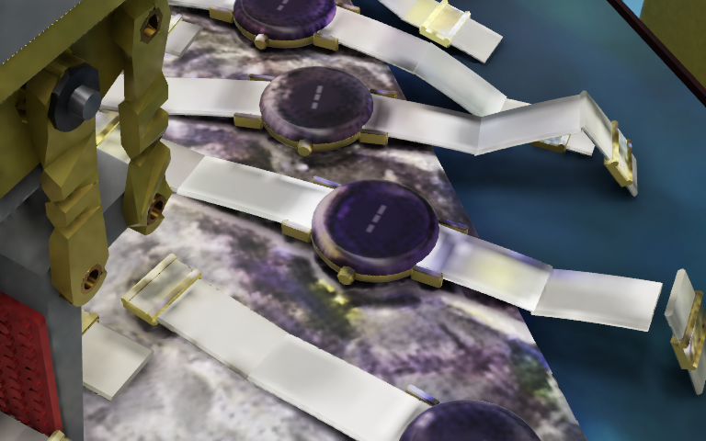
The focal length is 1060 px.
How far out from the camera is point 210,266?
290 mm

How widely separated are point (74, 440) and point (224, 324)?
0.06 m

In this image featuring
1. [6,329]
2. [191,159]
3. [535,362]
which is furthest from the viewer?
[191,159]

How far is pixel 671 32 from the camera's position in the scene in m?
0.70

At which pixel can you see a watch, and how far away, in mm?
(294, 96), 327 mm

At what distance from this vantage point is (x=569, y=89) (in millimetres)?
374

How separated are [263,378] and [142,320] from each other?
4.1 centimetres

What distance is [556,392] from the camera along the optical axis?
0.26 metres

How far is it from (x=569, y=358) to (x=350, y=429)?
0.246 feet

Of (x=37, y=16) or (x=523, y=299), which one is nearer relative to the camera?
(x=37, y=16)

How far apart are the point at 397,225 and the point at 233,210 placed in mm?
50

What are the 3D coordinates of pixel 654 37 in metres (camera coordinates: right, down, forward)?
(0.113, -0.069, 0.397)

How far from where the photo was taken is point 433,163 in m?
0.32

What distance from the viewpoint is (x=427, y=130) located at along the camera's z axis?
0.33m

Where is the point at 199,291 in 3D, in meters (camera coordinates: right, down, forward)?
(-0.041, 0.019, 0.281)

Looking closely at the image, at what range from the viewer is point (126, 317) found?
279 mm

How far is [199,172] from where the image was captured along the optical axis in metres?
0.31

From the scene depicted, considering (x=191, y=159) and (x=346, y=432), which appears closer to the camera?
(x=346, y=432)
